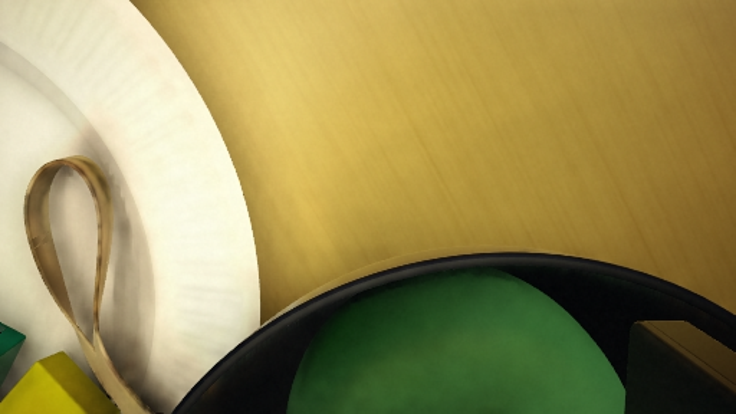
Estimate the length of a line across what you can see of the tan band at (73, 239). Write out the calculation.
Actual span ≈ 6.9 cm
Endpoints: (58, 159), (103, 386)
Apparent span = √((103 − 58)² + (386 − 159)²) = 231 px
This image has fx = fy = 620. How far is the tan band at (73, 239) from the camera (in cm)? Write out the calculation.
Depth = focal length × actual span / apparent span = 620 × 6.9 / 231 = 18.5 cm
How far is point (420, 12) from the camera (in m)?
0.18
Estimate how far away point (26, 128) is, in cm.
18.1
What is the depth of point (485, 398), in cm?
10.8
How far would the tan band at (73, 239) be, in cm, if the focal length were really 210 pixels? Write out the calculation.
Depth = focal length × actual span / apparent span = 210 × 6.9 / 231 = 6.3 cm
